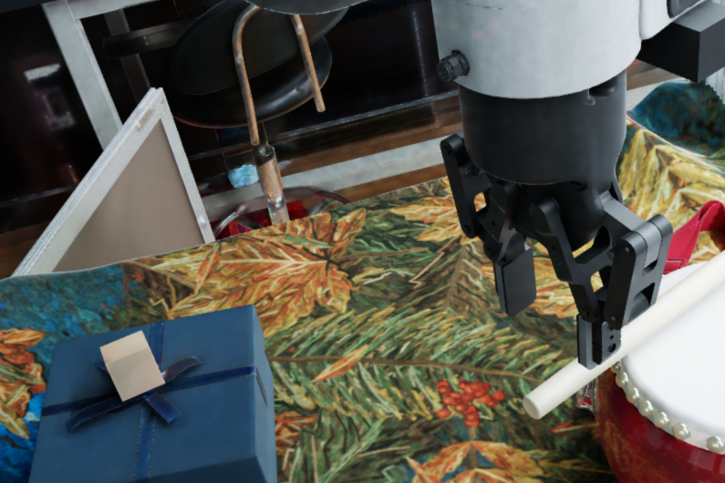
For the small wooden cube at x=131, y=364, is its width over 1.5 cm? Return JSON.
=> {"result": true}
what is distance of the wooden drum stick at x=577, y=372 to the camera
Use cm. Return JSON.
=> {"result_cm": 59.2}
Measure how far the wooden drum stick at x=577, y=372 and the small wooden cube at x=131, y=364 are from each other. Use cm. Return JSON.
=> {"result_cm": 29.7}
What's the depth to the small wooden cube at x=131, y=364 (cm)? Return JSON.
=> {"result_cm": 68.7}
